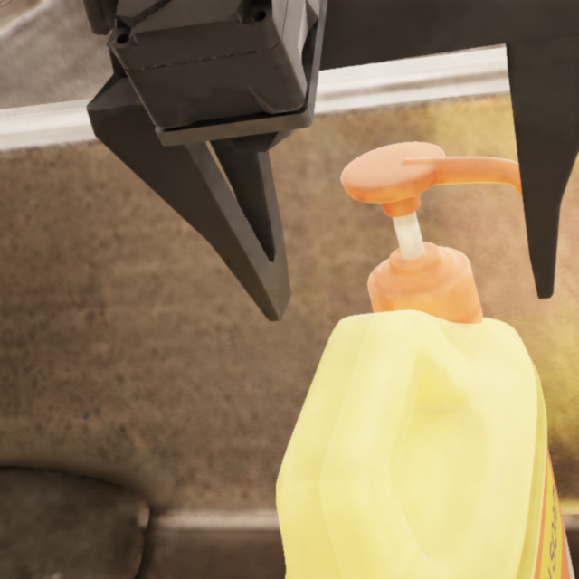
- more remote of the surface at x=400, y=365 and the surface at x=468, y=10: surface at x=400, y=365
- less depth (the surface at x=249, y=317 vs the surface at x=122, y=49): surface at x=122, y=49
- the surface at x=66, y=350 z distance from camera (centimetres): 58.3
- the surface at x=79, y=180 depth estimate (centimetres): 53.2
- distance between the surface at x=122, y=49 and the surface at x=79, y=180 (centimetres): 36.9
- the surface at x=340, y=152 observed depth (centimetres): 48.9
- straight-line distance the surface at x=66, y=350 to the surface at x=400, y=365 (centimetres): 32.5
